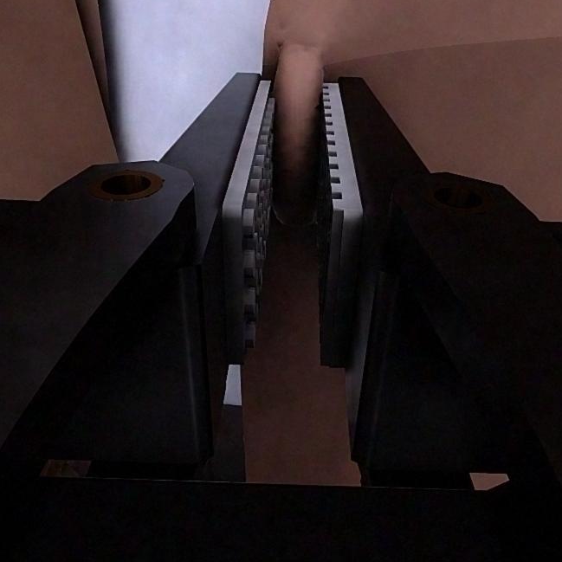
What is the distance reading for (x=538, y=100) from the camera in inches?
5.47

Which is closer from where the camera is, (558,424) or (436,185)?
(558,424)

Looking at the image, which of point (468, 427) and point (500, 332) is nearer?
point (500, 332)

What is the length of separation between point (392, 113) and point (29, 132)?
209 mm

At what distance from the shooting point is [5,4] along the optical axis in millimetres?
229

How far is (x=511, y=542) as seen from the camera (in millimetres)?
25

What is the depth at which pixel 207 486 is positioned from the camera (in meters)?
0.03

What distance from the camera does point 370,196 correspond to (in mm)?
55

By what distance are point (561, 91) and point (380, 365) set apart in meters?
0.13

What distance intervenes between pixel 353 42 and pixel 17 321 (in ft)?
0.30

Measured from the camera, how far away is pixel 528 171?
151mm

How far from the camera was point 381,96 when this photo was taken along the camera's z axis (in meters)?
0.11

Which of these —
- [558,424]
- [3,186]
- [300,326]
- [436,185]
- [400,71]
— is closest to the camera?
[558,424]

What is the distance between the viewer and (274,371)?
148 millimetres

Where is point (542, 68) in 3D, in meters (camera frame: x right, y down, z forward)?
(0.068, -0.055, 0.134)

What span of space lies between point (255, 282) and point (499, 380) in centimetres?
4.1

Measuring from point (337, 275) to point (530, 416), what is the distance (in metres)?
0.04

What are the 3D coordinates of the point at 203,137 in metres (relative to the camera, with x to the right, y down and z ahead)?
(-0.010, -0.018, 0.069)

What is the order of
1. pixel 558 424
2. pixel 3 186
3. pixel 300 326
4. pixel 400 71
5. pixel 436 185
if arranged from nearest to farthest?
pixel 558 424
pixel 436 185
pixel 400 71
pixel 300 326
pixel 3 186

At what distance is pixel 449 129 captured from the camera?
0.428ft

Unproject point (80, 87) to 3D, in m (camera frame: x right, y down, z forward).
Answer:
(-0.091, -0.088, 0.246)

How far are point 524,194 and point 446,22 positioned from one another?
6.3 centimetres

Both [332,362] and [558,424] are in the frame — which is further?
[332,362]
